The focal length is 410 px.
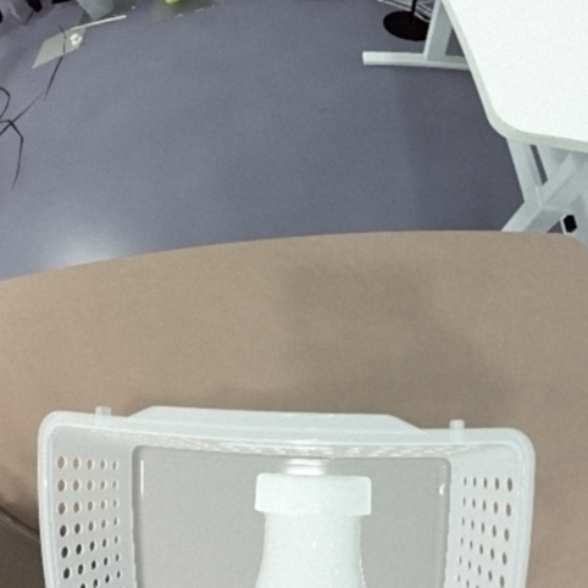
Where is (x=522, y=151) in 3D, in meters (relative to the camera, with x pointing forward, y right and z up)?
(0.774, 0.491, 0.332)

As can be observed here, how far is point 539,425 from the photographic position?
0.20 meters

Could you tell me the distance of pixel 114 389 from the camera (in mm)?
234

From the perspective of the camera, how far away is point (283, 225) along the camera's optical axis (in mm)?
1228

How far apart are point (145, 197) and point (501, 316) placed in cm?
130.6

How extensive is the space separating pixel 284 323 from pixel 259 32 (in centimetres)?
175.5

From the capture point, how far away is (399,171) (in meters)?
1.25

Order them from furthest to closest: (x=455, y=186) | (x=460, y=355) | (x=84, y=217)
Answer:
(x=84, y=217), (x=455, y=186), (x=460, y=355)

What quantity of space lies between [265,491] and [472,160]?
1.36 meters

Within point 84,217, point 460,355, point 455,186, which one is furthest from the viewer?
point 84,217

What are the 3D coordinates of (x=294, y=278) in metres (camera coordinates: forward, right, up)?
(0.244, 0.000, 0.009)

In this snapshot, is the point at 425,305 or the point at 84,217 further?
the point at 84,217

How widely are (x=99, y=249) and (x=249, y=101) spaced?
73.8cm

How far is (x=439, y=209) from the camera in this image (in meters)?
1.20

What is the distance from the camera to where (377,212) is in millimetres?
1213

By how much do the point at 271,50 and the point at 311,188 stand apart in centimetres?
73.0

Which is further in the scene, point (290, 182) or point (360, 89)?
point (360, 89)

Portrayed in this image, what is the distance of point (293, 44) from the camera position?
1.49 meters

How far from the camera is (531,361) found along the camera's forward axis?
0.21 metres

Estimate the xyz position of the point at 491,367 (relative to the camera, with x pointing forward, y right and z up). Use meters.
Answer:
(0.216, 0.115, -0.041)

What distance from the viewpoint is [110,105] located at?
4.895 ft

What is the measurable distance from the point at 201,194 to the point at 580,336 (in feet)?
4.03

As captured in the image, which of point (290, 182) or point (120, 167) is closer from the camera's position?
point (290, 182)
